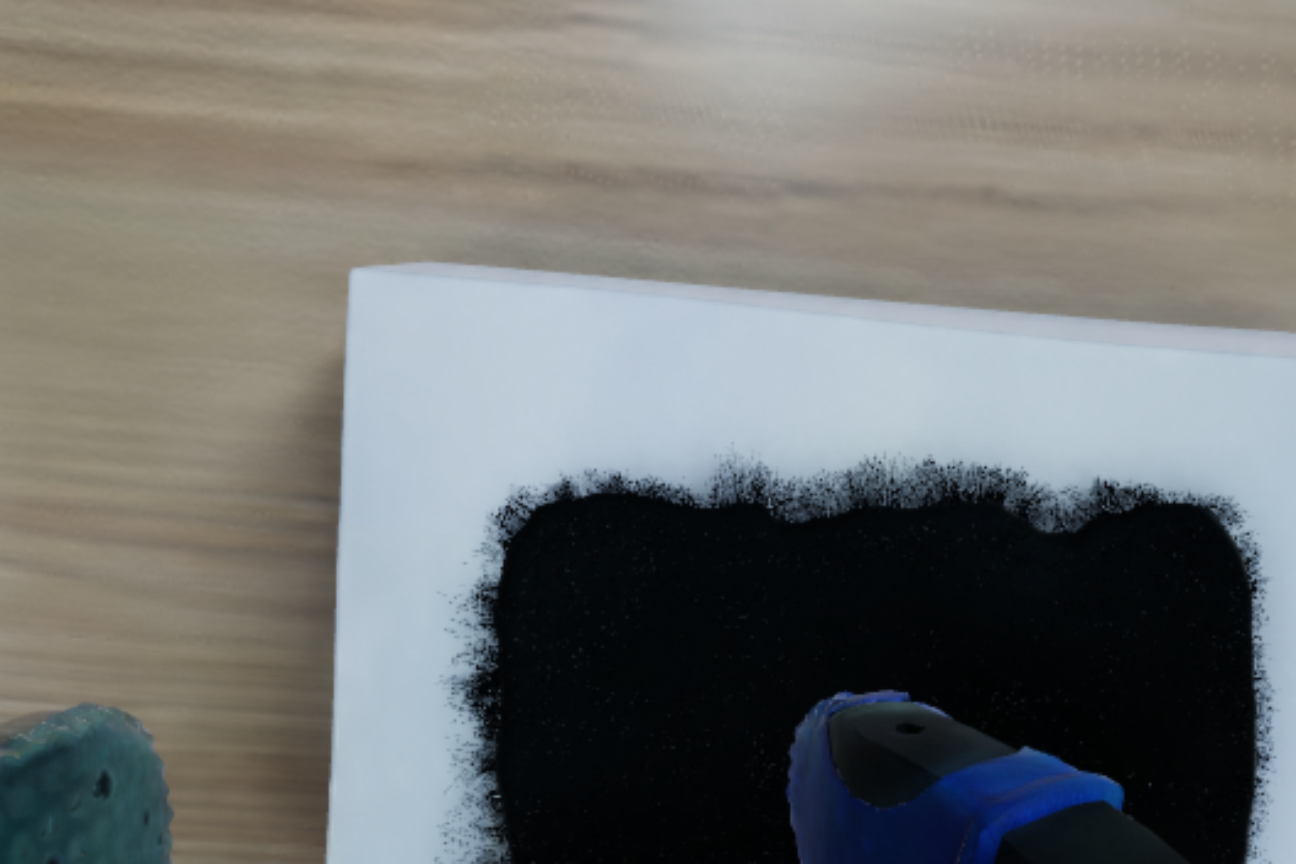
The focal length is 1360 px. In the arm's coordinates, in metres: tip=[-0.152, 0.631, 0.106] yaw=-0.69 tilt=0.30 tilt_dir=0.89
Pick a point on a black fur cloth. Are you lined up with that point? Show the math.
Black fur cloth: at (1149, 602)
Where the gripper would land: (509, 599)
Offset right in the image ≈ 0.077 m
Offset up in the image ≈ -0.002 m
Image right, in the arm's axes = (cos(yaw), sin(yaw)) = (cos(-0.69), sin(-0.69)) = (0.771, -0.637)
Image up, in the arm's axes = (-sin(yaw), cos(yaw)) = (0.637, 0.771)
Move = offset right * image right + offset up * image up = 0.077 * (0.771, -0.637) + (-0.002) * (0.637, 0.771) = (0.058, -0.051) m
Target = tip + move = (-0.152, 0.631) + (0.058, -0.051) = (-0.094, 0.580) m
Distance to move = sqrt(0.058^2 + (-0.051)^2) = 0.077 m
Lined up (within 0.02 m)? 0.077 >= 0.02, so no
